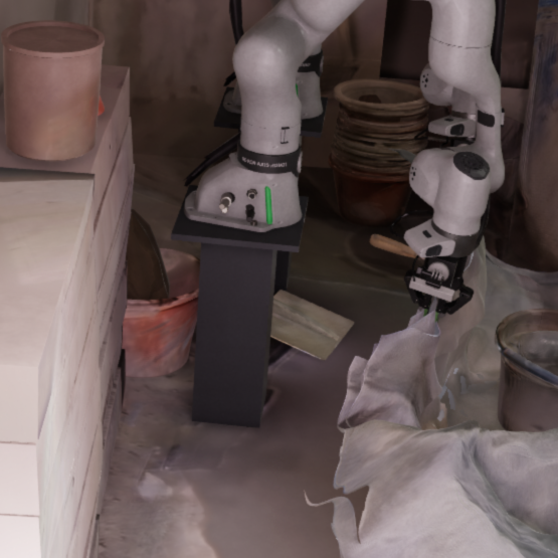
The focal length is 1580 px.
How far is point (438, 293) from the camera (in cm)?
282.0
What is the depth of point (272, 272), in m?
3.04
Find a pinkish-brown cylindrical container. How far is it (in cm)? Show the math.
Location: (58, 97)
Endpoints: (4, 90), (99, 90)
Span in the image = 99 − 4 = 95 px
Physical span ≈ 14.5 cm
Depth = focal length × physical span ÷ span in the image = 1580 × 14.5 ÷ 95 = 241.2 cm
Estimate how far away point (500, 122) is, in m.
2.88
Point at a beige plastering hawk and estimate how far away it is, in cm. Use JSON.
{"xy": [289, 310], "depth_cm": 350.5}
